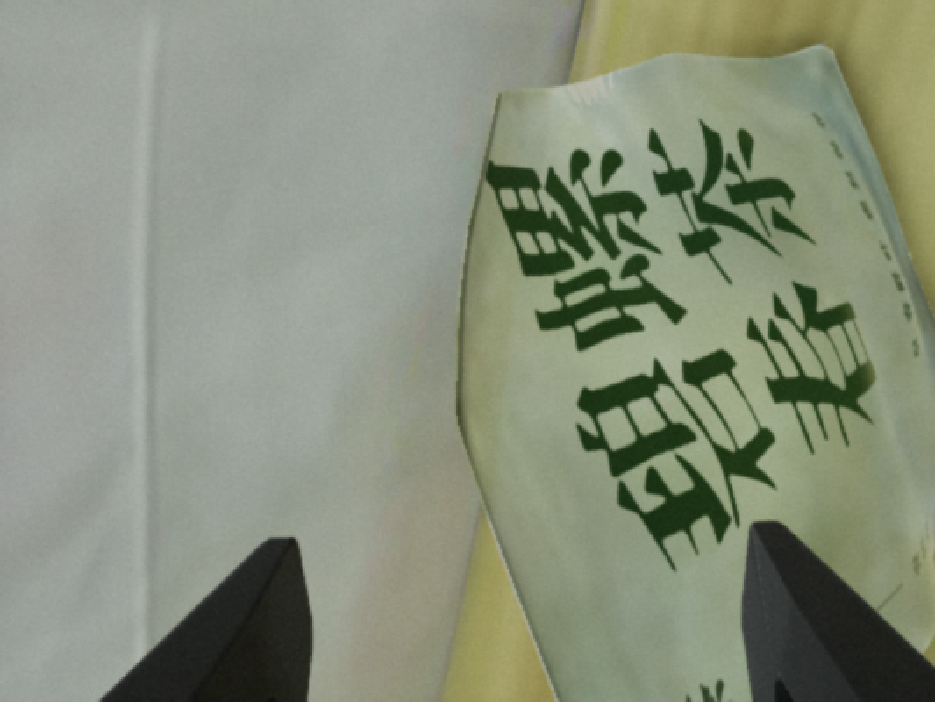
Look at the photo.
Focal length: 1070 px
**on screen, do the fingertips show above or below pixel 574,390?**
Below

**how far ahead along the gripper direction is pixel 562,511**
About 2.6 inches

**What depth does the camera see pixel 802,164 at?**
About 11.0 inches

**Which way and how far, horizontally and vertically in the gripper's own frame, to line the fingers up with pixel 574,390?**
0.4 inches to the right, then 1.6 inches down

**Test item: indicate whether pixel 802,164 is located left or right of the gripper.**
Right

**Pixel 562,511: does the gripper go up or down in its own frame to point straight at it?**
Down

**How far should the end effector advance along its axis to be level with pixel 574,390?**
About 3.5 inches

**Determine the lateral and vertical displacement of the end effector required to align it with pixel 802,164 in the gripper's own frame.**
2.9 inches to the right, then 1.3 inches down

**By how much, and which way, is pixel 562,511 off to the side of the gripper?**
0.2 inches to the right

